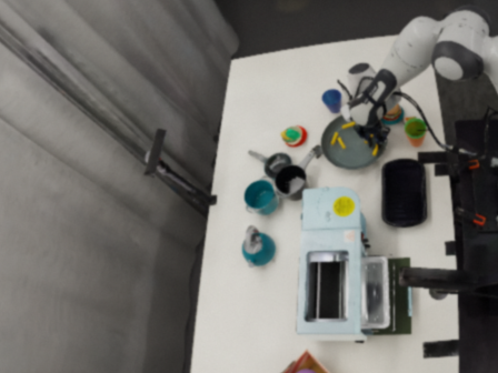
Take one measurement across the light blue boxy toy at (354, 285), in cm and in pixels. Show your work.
Physical size ≈ 44.2 cm
Edges: (354, 191), (354, 340)
Apparent size = 340 - 191 = 149 px
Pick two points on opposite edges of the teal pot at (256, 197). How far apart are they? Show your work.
Physical size ≈ 13.6 cm
Edges: (261, 177), (261, 215)
Apparent size = 215 - 177 = 38 px
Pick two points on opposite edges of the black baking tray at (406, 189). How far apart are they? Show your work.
Physical size ≈ 15.2 cm
Edges: (381, 193), (425, 193)
Apparent size = 425 - 381 = 44 px
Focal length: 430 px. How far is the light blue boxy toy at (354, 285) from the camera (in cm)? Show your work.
Distance from the camera = focal length * physical size / apparent size = 430 * 44.2 / 149 = 127.6 cm
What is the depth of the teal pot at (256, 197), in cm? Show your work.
Distance from the camera = focal length * physical size / apparent size = 430 * 13.6 / 38 = 153.9 cm
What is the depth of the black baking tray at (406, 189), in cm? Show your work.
Distance from the camera = focal length * physical size / apparent size = 430 * 15.2 / 44 = 148.5 cm
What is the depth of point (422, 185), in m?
1.404
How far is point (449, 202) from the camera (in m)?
1.385
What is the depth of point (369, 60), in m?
1.693
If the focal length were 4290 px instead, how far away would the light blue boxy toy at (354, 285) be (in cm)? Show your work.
Distance from the camera = focal length * physical size / apparent size = 4290 * 44.2 / 149 = 1272.6 cm
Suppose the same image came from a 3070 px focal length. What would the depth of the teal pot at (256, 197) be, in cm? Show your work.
Distance from the camera = focal length * physical size / apparent size = 3070 * 13.6 / 38 = 1098.7 cm
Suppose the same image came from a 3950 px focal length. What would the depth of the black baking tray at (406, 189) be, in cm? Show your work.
Distance from the camera = focal length * physical size / apparent size = 3950 * 15.2 / 44 = 1364.5 cm
